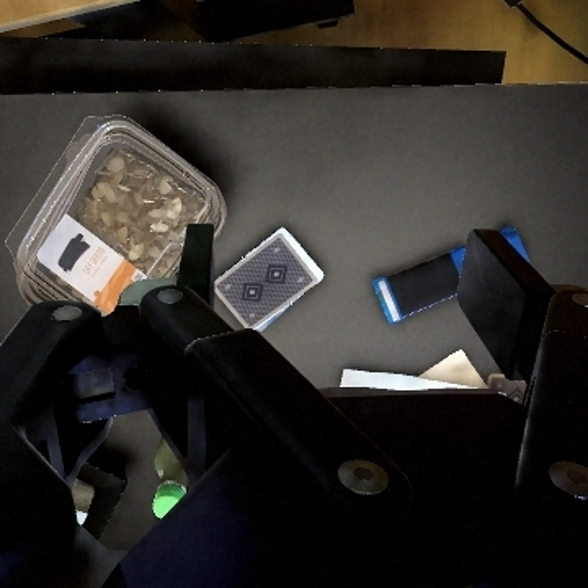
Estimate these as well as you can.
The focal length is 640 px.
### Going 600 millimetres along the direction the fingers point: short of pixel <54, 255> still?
No.

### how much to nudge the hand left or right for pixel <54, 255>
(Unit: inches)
Left by 7.3 inches.

